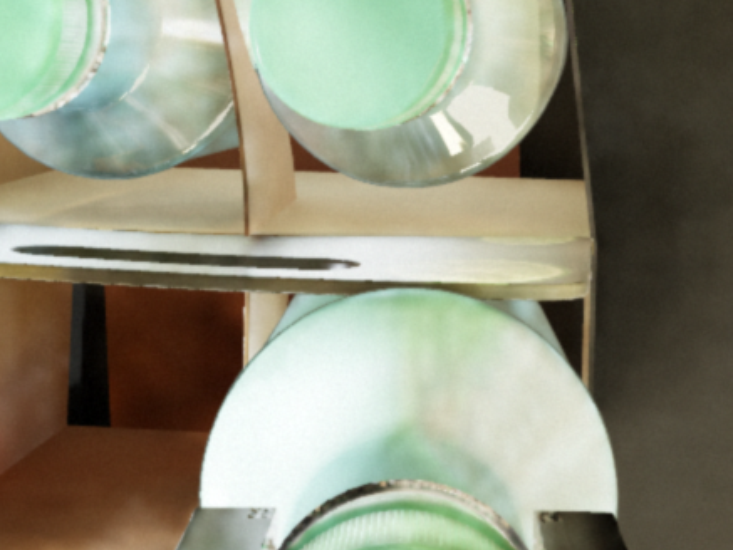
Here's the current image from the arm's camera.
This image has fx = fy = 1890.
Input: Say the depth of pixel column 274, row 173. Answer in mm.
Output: Along the camera's viewing axis, pixel column 274, row 173 is 302mm out.
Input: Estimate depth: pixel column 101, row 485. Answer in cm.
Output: The camera sees pixel column 101, row 485 at a depth of 35.5cm.
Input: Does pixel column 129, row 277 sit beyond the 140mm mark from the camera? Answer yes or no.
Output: yes
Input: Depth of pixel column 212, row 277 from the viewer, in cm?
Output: The z-distance from the camera to pixel column 212, row 277 is 22.8cm.
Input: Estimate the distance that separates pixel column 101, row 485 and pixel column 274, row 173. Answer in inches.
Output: The distance from pixel column 101, row 485 to pixel column 274, row 173 is 3.3in.
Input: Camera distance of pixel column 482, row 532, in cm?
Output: The depth of pixel column 482, row 532 is 16.2cm.
